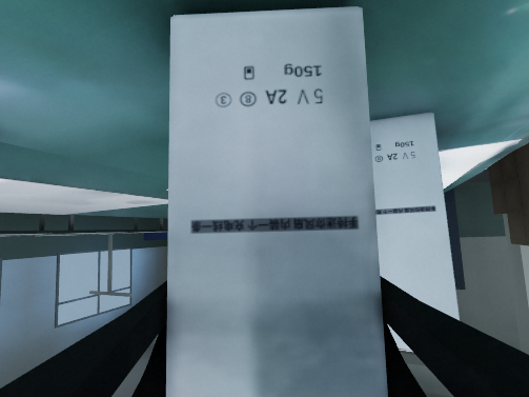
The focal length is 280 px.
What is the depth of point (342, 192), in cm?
8.9
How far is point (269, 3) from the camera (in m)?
0.107
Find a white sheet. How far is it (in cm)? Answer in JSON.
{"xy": [454, 160], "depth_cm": 38.0}
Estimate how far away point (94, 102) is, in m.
0.178
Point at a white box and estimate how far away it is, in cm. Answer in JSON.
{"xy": [265, 151], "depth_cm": 9.1}
